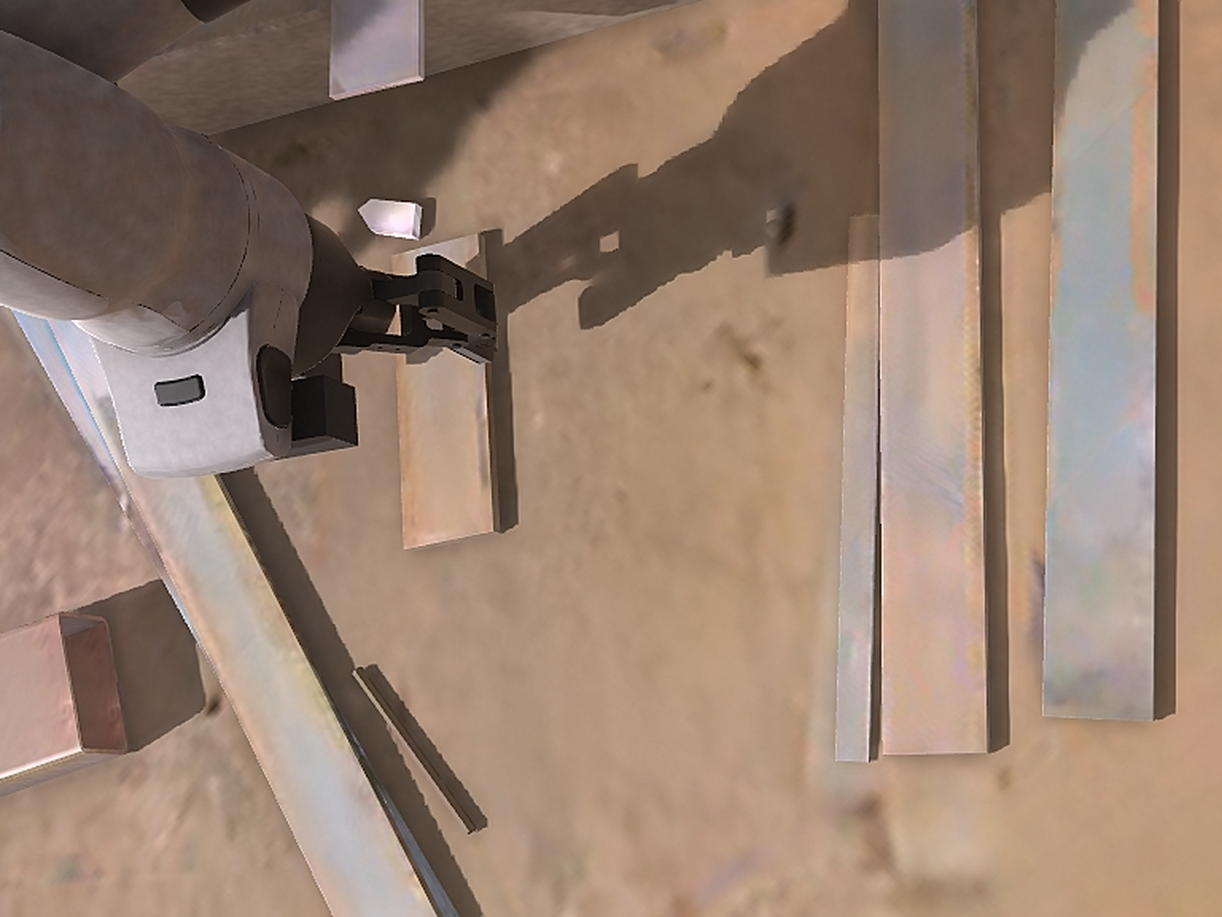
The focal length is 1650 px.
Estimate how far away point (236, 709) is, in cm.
85.5
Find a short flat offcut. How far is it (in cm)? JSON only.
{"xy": [459, 425], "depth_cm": 85.0}
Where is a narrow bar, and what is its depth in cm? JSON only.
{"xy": [858, 320], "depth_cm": 80.0}
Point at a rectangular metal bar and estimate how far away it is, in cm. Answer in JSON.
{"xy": [53, 704], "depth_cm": 85.6}
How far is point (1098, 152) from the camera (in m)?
0.775
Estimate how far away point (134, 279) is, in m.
0.581
